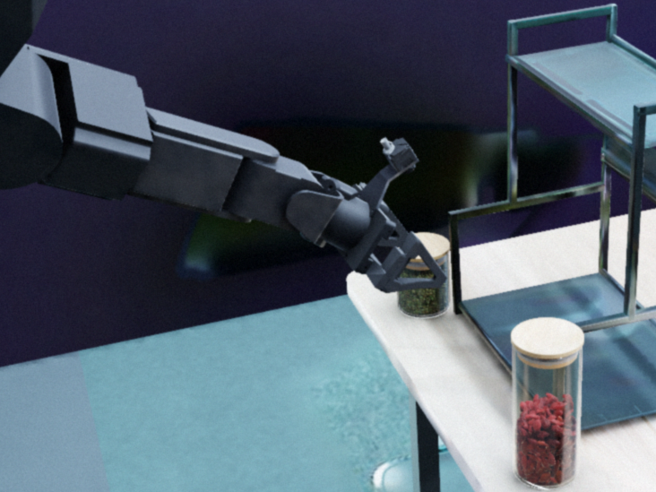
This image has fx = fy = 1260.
closer to viewer pixel column 47, row 458 vs pixel column 455, row 427: Pixel column 455, row 427.
distance camera to pixel column 365, row 55: 8 feet.
pixel column 515, row 276 / pixel column 365, row 55 distance: 3 feet.
distance from pixel column 353, row 162 to pixel column 268, row 286: 1 foot.
pixel column 315, row 132 z-depth: 8 feet.
